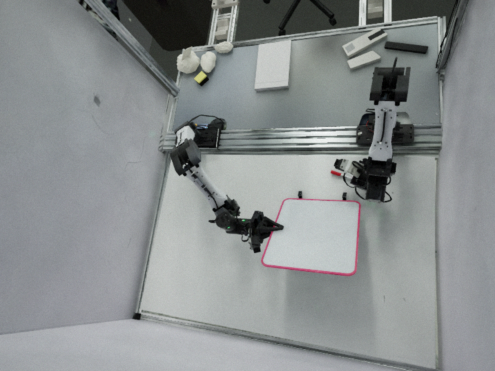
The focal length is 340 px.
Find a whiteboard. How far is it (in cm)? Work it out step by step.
Pixel: (316, 226)
Edge pixels: (270, 232), (358, 239)
Span in the image = √((358 − 270)² + (239 − 232)²) = 88 px
True span ≈ 28.2 cm
Distance from the camera = focal length × true span / span in the image = 340 × 28.2 / 88 = 109.0 cm
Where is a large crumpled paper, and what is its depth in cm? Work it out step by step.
Pixel: (191, 64)
Edge pixels: (182, 54), (193, 71)
Span in the image = √((193 − 182)² + (71 − 54)²) = 20 px
True span ≈ 9.5 cm
Distance from the camera = focal length × true span / span in the image = 340 × 9.5 / 20 = 161.5 cm
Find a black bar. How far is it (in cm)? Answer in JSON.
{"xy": [399, 47], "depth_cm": 135.4}
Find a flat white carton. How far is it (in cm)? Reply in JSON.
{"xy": [273, 60], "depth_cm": 152.3}
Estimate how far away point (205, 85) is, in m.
1.634
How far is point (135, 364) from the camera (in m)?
0.800
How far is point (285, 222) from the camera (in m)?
1.174
